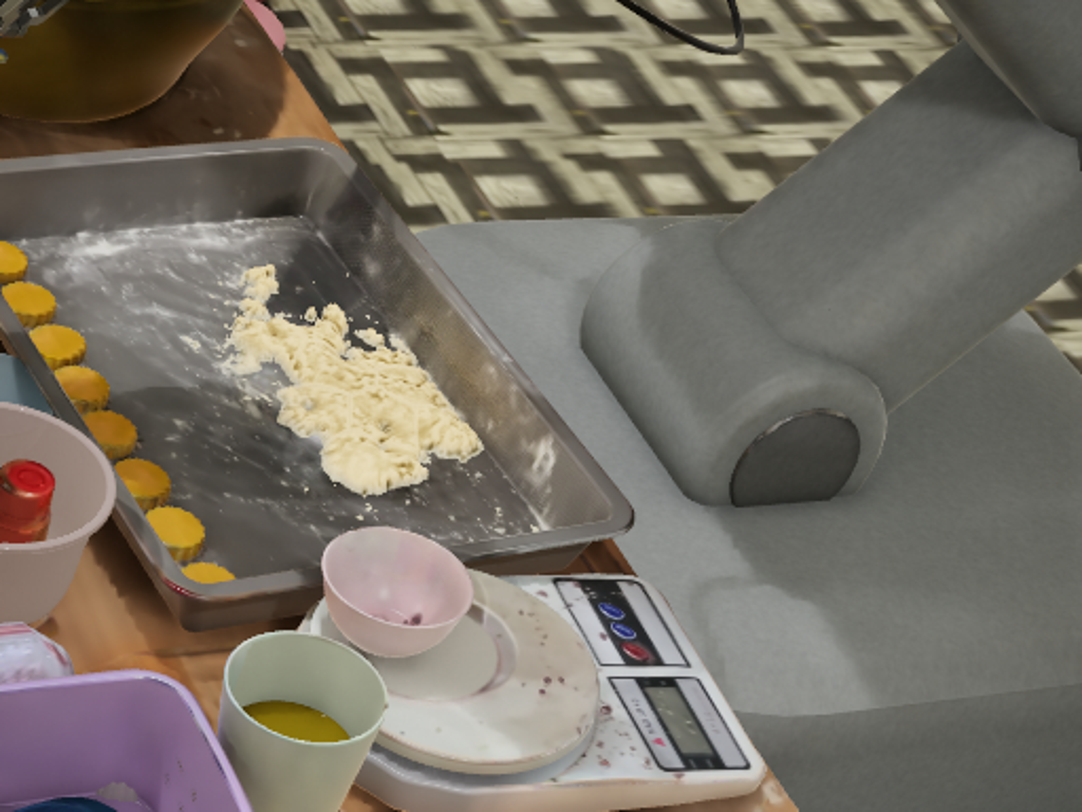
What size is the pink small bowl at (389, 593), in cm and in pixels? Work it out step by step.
Physical size ~ 8.4 cm
Edges: (325, 592), (472, 592)
Size in the image = 472 - 325 = 147 px
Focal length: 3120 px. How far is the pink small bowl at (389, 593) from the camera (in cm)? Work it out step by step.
Distance = focal length * physical size / size in the image = 3120 * 8.4 / 147 = 178.3 cm
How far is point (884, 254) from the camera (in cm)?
209.5
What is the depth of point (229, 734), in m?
1.575
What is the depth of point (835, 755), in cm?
201.5
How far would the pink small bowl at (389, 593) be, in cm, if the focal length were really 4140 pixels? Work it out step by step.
Distance = focal length * physical size / size in the image = 4140 * 8.4 / 147 = 236.6 cm
